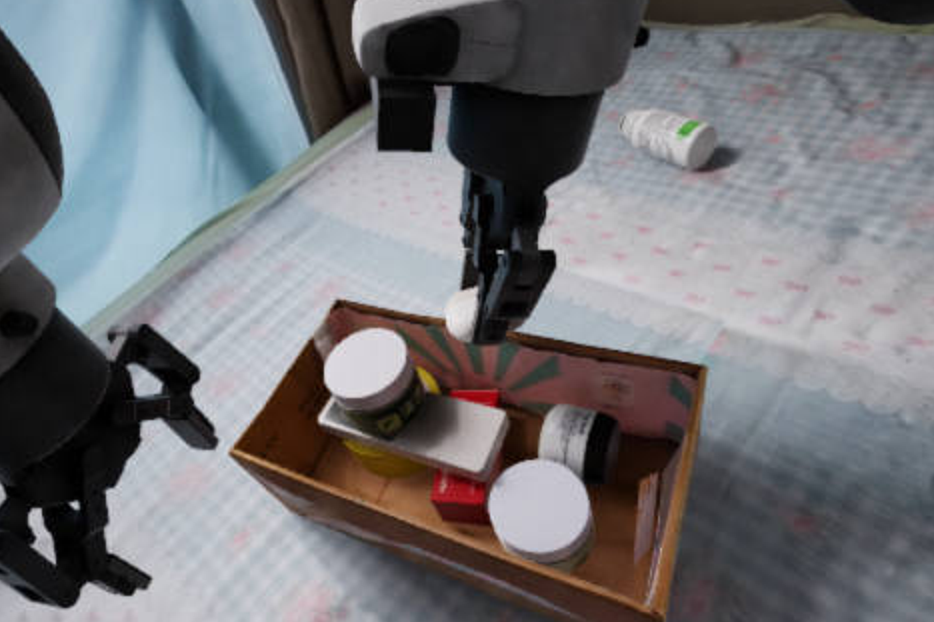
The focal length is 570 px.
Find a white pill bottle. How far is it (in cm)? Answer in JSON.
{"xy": [681, 139], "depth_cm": 62.0}
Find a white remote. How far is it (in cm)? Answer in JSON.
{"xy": [459, 437], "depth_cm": 41.8}
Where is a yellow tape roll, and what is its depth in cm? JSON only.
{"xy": [399, 469], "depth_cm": 46.7}
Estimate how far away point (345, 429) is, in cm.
45.7
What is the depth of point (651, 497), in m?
0.334
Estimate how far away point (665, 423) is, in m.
0.409
